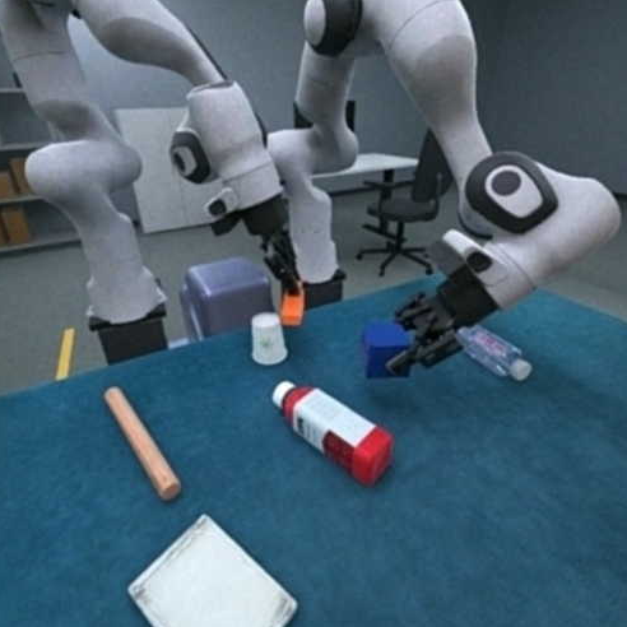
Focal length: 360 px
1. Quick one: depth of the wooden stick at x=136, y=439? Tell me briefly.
Depth: 52.7 cm.
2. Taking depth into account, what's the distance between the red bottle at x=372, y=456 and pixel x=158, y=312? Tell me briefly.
Around 62.3 cm, point to point.
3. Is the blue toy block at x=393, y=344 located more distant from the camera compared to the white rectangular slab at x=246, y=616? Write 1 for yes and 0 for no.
1
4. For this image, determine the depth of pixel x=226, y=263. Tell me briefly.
Its depth is about 108.6 cm.
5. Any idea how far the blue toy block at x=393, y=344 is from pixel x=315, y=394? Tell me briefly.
I'd say 14.0 cm.
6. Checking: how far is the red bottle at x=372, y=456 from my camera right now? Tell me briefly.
47.4 cm, roughly.
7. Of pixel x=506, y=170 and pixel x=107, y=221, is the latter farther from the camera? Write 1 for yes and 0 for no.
1
